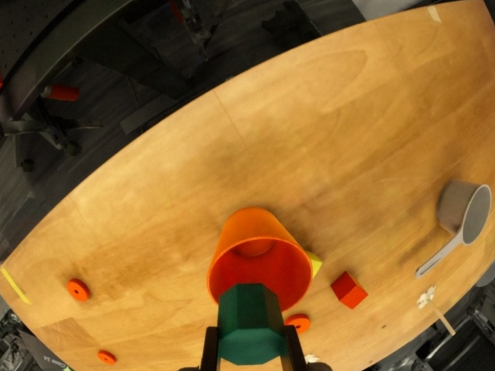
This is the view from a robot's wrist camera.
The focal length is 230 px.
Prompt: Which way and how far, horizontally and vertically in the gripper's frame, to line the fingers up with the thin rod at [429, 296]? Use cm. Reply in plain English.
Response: The sideways and vertical offset from the gripper's axis to the thin rod at [429, 296] is 35.3 centimetres to the right and 15.7 centimetres down.

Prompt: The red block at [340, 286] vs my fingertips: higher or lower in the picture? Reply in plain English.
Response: The red block at [340, 286] is higher in the picture.

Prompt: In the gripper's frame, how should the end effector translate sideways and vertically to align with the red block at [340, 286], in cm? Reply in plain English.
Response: To center the red block at [340, 286] on the tool axis, the gripper moves 11.9 centimetres to the right and 6.8 centimetres down.

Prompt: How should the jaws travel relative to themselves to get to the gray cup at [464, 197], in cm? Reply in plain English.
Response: 27.9 centimetres to the right, 5.0 centimetres up and 8.8 centimetres forward from the fingertips.

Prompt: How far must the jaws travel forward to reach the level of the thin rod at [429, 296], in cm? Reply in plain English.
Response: Roughly 13.2 centimetres.

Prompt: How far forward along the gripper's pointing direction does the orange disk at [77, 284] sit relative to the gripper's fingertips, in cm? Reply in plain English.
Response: Approximately 11.3 centimetres.

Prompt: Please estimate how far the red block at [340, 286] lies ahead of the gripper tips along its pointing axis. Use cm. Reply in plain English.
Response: 11.4 centimetres from the fingertips.

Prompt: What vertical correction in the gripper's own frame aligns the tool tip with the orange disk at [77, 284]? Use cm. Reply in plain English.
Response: The gripper's vertical error to the orange disk at [77, 284], expressed in its own frame, is 8.0 centimetres down.

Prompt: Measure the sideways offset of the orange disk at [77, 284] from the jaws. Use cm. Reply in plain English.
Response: It comes to 22.4 centimetres to the left.

